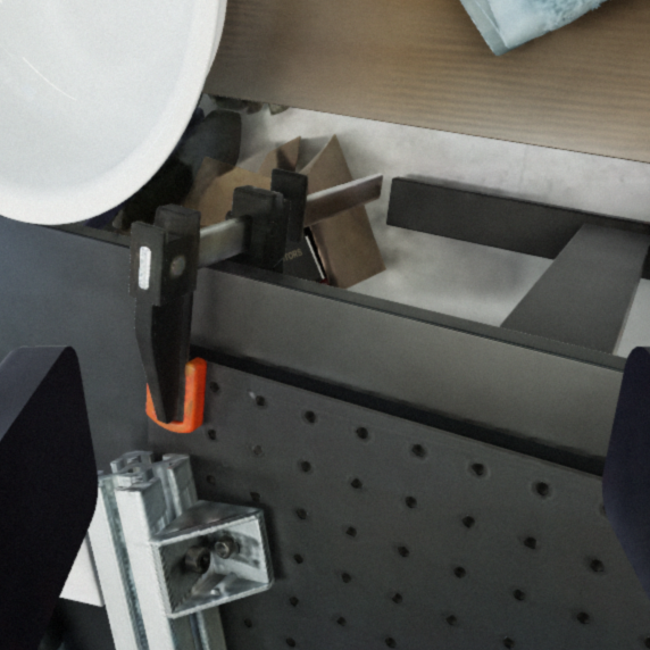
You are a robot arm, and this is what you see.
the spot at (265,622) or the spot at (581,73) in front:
spot at (581,73)
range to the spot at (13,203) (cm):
33.4
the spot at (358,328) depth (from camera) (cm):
31.8
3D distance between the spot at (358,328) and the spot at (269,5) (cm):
14.9
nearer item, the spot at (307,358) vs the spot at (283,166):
spot at (307,358)
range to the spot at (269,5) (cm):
32.7
